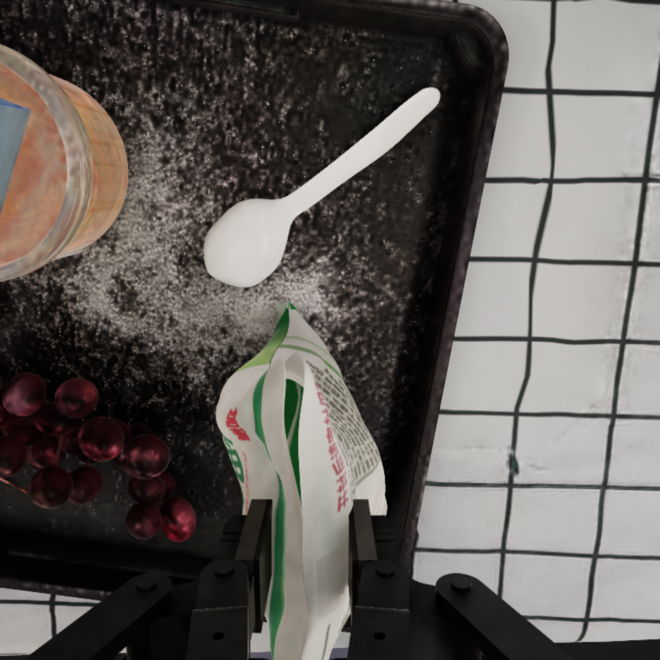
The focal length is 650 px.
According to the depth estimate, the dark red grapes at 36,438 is 29.8 cm from the camera.
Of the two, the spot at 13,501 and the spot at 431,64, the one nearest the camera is the spot at 431,64.
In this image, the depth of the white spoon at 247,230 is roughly 28.9 cm.
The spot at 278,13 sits 26.5 cm from the camera.
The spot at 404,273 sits 30.3 cm from the camera.
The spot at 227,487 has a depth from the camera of 33.0 cm.
